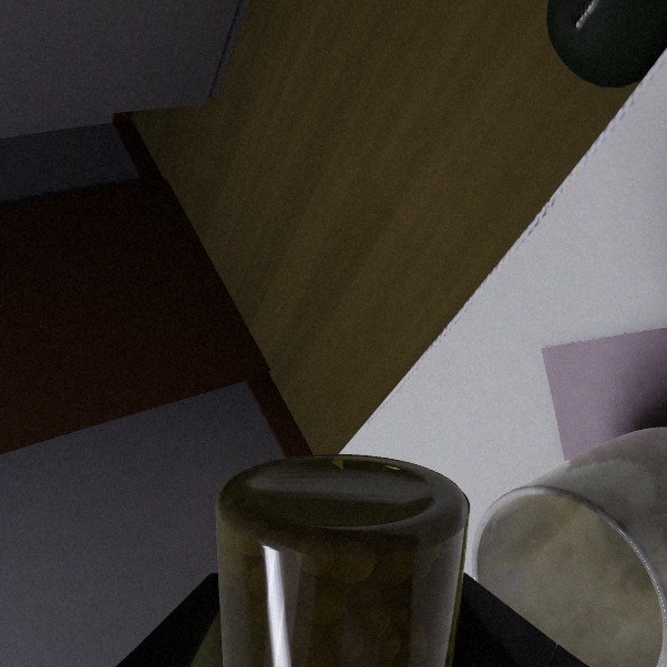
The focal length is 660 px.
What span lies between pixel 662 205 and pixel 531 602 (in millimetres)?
147

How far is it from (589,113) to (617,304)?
2.854ft

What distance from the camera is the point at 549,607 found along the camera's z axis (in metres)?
0.22

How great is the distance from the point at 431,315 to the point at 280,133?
66.1 cm

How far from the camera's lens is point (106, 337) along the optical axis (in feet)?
6.07

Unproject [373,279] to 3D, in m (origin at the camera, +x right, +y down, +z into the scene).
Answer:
(0.092, -0.123, 1.514)

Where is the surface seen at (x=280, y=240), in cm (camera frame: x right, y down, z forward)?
(-14.1, -25.3, 179.6)

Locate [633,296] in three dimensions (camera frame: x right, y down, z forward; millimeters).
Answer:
(111, -16, 231)

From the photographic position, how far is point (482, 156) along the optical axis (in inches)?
46.43

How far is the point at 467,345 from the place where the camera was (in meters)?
0.31

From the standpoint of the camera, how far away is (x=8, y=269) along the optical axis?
185.3 centimetres

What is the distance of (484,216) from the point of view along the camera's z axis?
1.21 metres

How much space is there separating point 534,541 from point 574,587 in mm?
27

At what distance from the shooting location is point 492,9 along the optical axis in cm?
107.1

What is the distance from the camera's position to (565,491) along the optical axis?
0.560 ft

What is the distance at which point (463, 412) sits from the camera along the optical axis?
12.54 inches

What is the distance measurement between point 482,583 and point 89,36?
164.5 centimetres

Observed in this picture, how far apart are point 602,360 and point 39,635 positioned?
4.960ft
